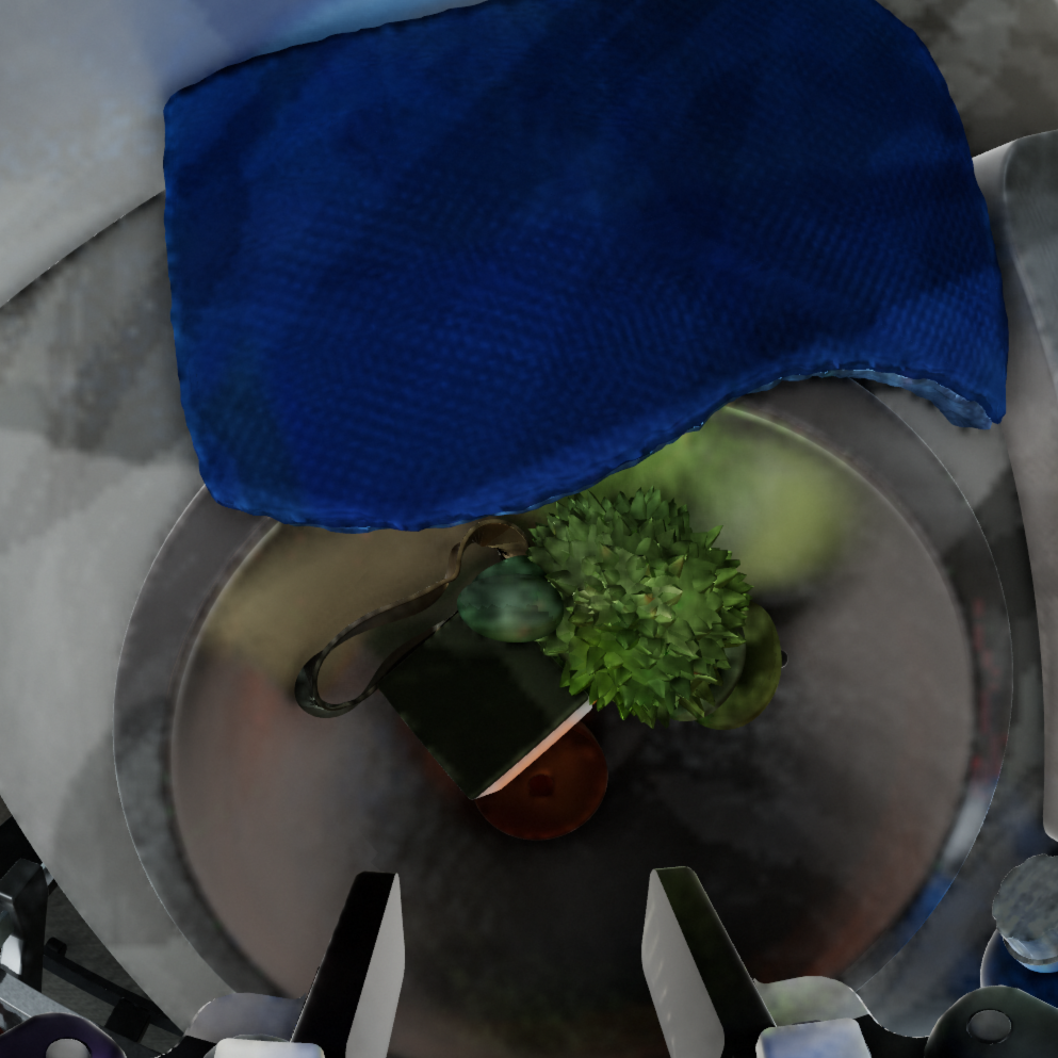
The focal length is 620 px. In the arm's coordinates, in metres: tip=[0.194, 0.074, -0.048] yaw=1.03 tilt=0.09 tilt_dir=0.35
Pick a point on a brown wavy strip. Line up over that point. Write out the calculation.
Brown wavy strip: at (509, 542)
Spot straight below the gripper: (504, 785)
Gap right in the image ≈ 0.002 m
Gap up in the image ≈ 0.054 m
Image right, in the arm's axes = (cos(yaw), sin(yaw)) = (cos(1.03), sin(1.03)) = (0.515, 0.857)
Image up, in the arm's axes = (-sin(yaw), cos(yaw)) = (-0.857, 0.515)
Move = gap right · image right + gap up · image up = 0.002 · (0.515, 0.857) + 0.054 · (-0.857, 0.515) = (-0.045, 0.030) m
Target = tip + move = (0.194, 0.074) + (-0.045, 0.030) = (0.149, 0.104) m
Distance to move = √((-0.045)² + 0.030²) = 0.054 m
Lined up already (within 0.02 m)? 0.054 ≥ 0.02, so no
